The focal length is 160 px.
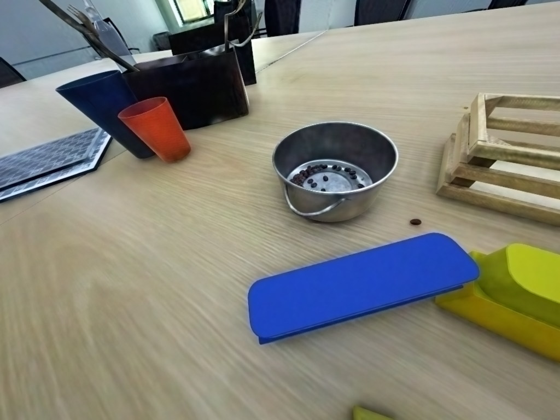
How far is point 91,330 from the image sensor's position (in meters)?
0.148

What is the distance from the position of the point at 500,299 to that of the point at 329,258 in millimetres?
99

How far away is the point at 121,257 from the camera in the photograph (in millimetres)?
192

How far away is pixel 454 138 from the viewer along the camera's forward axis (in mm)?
212

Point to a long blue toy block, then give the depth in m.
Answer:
(419,275), 0.086 m

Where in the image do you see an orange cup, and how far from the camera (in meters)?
(168, 136), 0.270 meters

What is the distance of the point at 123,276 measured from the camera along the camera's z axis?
6.93 inches

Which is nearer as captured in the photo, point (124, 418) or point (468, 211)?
point (124, 418)

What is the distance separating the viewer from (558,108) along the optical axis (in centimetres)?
16.1

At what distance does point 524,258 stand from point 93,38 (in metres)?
0.611

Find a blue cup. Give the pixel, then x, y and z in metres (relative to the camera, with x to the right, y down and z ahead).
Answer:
(105, 97), at (-0.258, -0.167, 0.242)

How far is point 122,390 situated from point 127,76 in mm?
469

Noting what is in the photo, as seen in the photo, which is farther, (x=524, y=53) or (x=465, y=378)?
(x=524, y=53)

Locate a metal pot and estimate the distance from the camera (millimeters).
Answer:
[359, 154], 209 millimeters

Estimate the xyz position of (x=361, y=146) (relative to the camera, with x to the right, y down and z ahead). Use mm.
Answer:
(100, -78, 201)

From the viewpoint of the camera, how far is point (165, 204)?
237 millimetres

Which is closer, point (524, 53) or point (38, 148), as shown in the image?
point (524, 53)

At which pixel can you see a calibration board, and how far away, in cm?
[12, 164], 37.8 cm

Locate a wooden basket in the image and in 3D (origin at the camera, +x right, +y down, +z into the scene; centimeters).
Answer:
(506, 186), at (19.9, -2.1, 14.4)

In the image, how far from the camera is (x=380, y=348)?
0.114m

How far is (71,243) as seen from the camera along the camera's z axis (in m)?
0.217

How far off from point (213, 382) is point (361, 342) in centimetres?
10.9

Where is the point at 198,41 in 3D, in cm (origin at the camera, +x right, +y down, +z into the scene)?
(-23.9, -49.1, 47.7)
